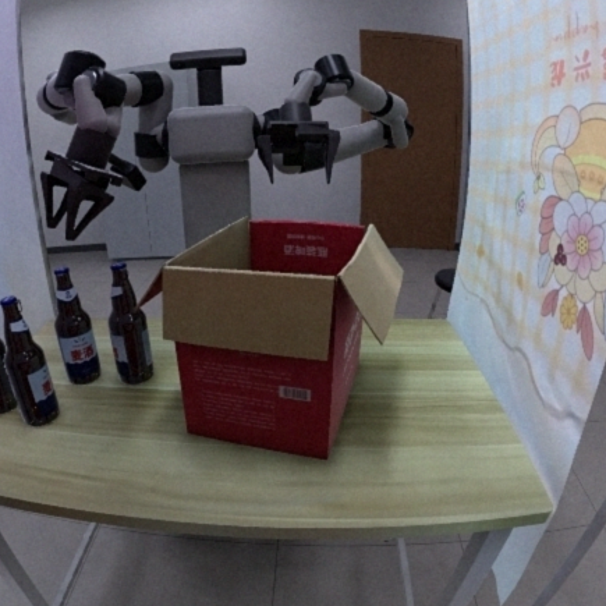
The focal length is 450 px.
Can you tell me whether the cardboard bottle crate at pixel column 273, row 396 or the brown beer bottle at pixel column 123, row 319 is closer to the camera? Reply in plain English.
Of the cardboard bottle crate at pixel column 273, row 396 and the brown beer bottle at pixel column 123, row 319, the lower depth value goes to the cardboard bottle crate.
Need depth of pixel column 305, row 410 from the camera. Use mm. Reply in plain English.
The camera is separated from pixel column 305, row 410 by 569 millimetres.
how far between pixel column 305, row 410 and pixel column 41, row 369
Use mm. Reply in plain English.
Straight-line distance, pixel column 305, row 410 to pixel column 41, row 369: 418 millimetres.
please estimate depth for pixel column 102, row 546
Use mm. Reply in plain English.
The estimated depth of pixel column 102, row 546 from the camera is 1162 millimetres.
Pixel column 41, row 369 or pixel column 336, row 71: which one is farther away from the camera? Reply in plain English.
Looking at pixel column 41, row 369 and pixel column 336, row 71, the one further back is pixel column 336, row 71.
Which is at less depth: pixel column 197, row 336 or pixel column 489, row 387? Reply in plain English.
Between pixel column 197, row 336 and pixel column 489, row 387, the one that comes first in depth is pixel column 197, row 336.
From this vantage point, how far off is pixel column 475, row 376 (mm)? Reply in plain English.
From the lens, pixel column 475, row 376 is about 806 millimetres away.
